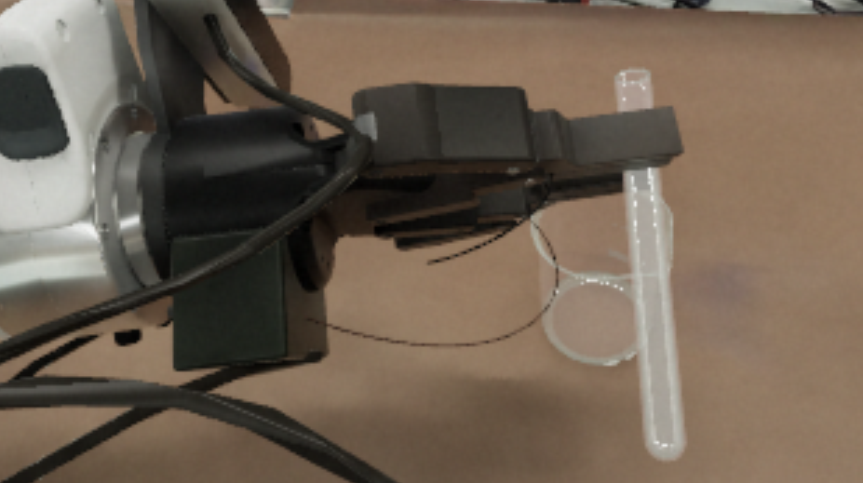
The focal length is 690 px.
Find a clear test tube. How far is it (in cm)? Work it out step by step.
Location: (646, 319)
Edges: (639, 170), (667, 460)
Size in pixels = sqrt((667 - 639)^2 + (460 - 170)^2) = 291 px
True size: about 10.6 cm
Depth = focal length * true size / size in pixels = 690 * 10.6 / 291 = 25.1 cm
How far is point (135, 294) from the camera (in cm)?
18.9
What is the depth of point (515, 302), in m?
0.461
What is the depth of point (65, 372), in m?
0.460
